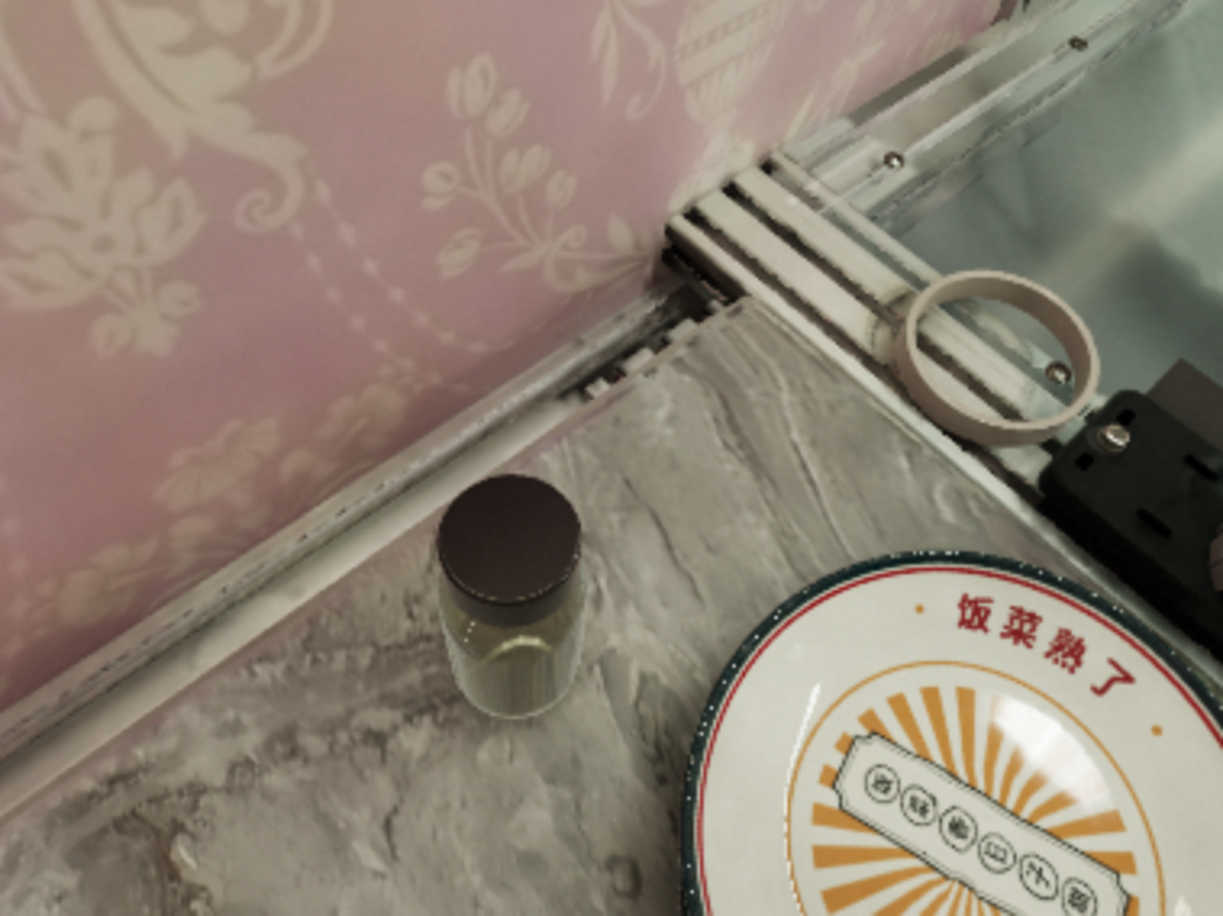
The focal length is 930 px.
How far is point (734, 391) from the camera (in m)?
0.435
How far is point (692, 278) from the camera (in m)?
0.500
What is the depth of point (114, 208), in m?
0.261
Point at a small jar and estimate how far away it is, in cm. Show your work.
Pixel: (543, 656)
Endpoints: (449, 645), (583, 636)
Apparent size = sqrt((583 - 449)^2 + (645 - 636)^2) = 134 px
Real size ≈ 4.3 cm
Depth = focal length * real size / apparent size = 930 * 4.3 / 134 = 29.8 cm
